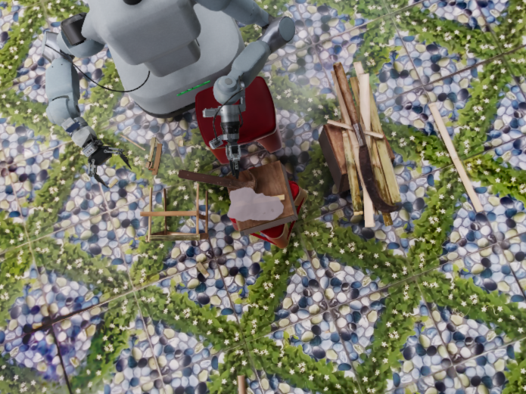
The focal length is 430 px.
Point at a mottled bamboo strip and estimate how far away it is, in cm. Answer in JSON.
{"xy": [357, 212], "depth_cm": 169.5}
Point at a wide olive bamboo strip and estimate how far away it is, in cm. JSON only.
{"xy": [396, 193], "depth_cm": 168.7}
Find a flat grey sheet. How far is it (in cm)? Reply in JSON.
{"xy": [244, 206], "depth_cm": 152.0}
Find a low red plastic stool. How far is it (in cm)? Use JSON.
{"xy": [282, 241], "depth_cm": 184.4}
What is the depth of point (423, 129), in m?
2.003
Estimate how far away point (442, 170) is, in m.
1.966
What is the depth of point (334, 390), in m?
1.846
